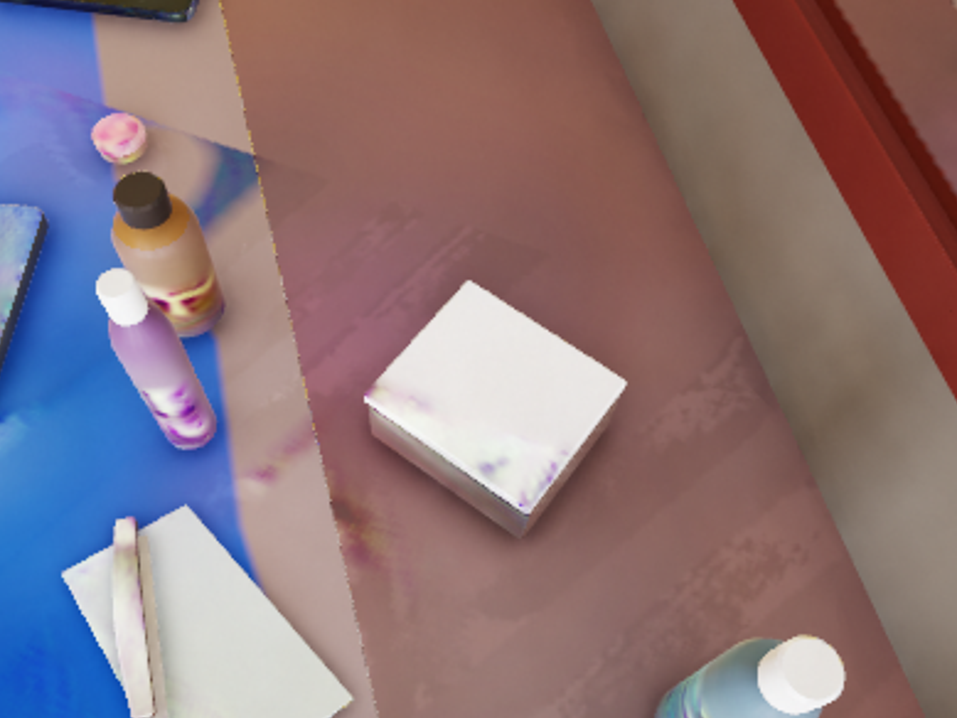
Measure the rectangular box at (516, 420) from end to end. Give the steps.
Physical span ≈ 12.1 cm
Edges: (409, 344), (577, 463)
Apparent span = √((577 − 409)² + (463 − 344)²) = 206 px
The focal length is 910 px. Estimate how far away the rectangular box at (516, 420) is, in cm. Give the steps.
Distance from the camera = focal length × physical span ÷ apparent span = 910 × 12.1 ÷ 206 = 53.5 cm
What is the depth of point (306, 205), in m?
0.649
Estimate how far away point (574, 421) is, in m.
0.520
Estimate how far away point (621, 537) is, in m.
0.550
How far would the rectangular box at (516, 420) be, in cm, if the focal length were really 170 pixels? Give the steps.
Distance from the camera = focal length × physical span ÷ apparent span = 170 × 12.1 ÷ 206 = 10.0 cm
